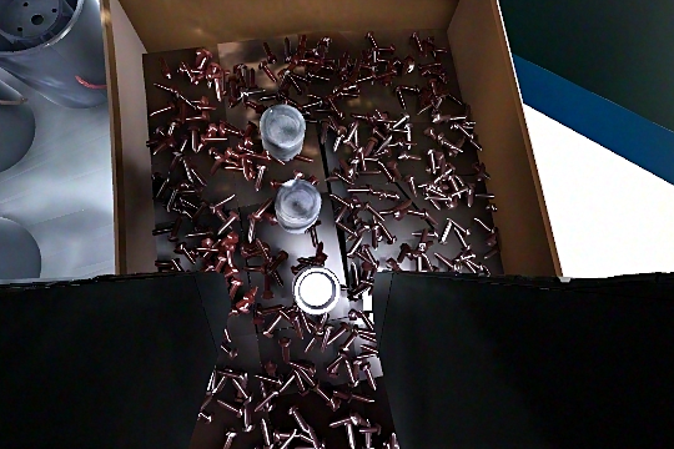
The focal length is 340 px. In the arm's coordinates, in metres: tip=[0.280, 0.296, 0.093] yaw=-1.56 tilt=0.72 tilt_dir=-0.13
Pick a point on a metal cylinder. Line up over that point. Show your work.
Metal cylinder: pixel (277, 134)
Where the gripper would land: (290, 263)
Offset right in the image ≈ -0.006 m
Offset up in the image ≈ 0.051 m
Image right, in the arm's axes = (cos(yaw), sin(yaw)) = (cos(-1.56), sin(-1.56)) = (0.011, -1.000)
Image up, in the arm's axes = (-sin(yaw), cos(yaw)) = (1.000, 0.011)
Move = offset right × image right + offset up × image up = -0.006 × (0.011, -1.000) + 0.051 × (1.000, 0.011) = (0.051, 0.007) m
Target = tip + move = (0.280, 0.296) + (0.051, 0.007) = (0.331, 0.303) m
Length of the move = √(0.051² + 0.007²) = 0.051 m
Lined up to begin with (within 0.02 m)? 0.051 ≥ 0.02, so no
